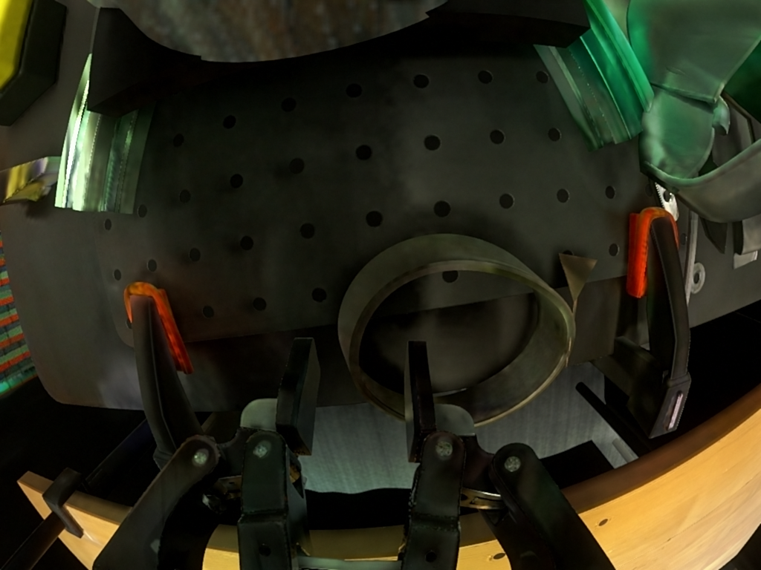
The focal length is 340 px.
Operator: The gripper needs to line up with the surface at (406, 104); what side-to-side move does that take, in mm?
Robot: right 18 mm
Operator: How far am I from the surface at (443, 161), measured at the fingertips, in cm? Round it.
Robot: 8 cm
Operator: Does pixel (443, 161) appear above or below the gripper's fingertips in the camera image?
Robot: above
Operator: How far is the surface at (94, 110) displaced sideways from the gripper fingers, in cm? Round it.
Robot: left 9 cm
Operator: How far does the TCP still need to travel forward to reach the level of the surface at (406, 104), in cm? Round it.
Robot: 5 cm
